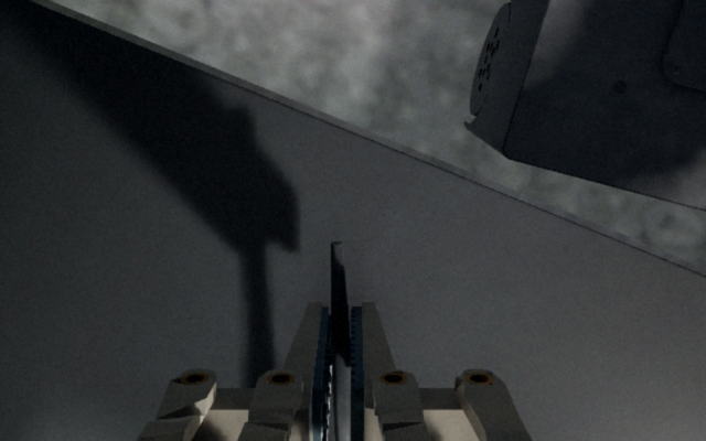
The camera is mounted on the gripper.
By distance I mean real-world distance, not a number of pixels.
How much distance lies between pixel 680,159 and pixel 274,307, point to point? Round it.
56 cm
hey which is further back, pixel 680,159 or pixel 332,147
pixel 680,159
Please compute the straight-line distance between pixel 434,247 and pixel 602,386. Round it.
8 cm
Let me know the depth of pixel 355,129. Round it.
24 cm
